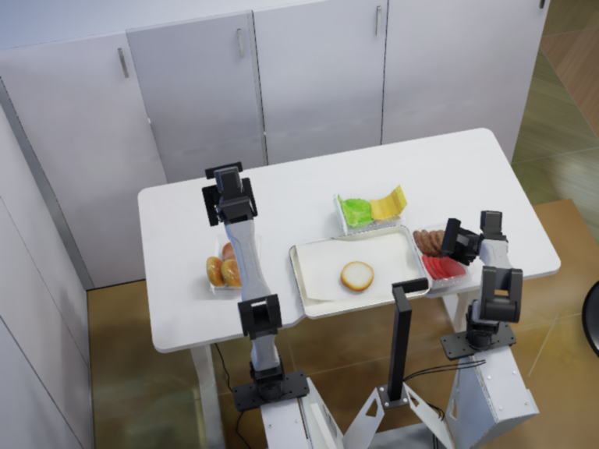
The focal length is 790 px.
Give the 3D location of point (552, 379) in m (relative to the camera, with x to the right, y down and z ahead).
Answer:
(0.951, 0.582, 2.977)

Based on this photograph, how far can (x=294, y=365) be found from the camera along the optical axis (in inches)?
120.19

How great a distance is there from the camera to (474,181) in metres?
2.510

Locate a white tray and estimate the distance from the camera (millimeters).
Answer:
(357, 304), 2238 millimeters

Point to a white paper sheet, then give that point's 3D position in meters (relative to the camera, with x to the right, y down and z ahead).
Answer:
(329, 261), at (0.088, 0.109, 2.324)

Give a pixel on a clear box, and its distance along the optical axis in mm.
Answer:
(381, 192), 2447 mm

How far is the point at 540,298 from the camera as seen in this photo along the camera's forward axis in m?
3.201

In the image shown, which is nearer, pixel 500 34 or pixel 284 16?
pixel 284 16

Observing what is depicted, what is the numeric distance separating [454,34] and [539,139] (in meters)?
1.285

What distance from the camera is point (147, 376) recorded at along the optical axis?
120.02 inches

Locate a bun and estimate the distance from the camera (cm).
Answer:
(353, 273), 227.5 cm

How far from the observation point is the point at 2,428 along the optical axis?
1.853 meters

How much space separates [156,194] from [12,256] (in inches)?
18.93

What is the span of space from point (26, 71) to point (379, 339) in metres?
1.628

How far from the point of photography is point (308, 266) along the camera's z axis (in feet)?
7.554

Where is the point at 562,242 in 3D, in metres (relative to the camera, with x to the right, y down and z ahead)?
(1.120, 0.078, 3.370)

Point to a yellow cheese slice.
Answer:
[388, 209]

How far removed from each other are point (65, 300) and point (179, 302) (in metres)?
0.813

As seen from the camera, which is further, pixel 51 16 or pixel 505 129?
pixel 505 129

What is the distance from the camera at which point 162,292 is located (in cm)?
229.0

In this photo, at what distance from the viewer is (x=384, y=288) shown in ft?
7.428

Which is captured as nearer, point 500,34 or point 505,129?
point 500,34
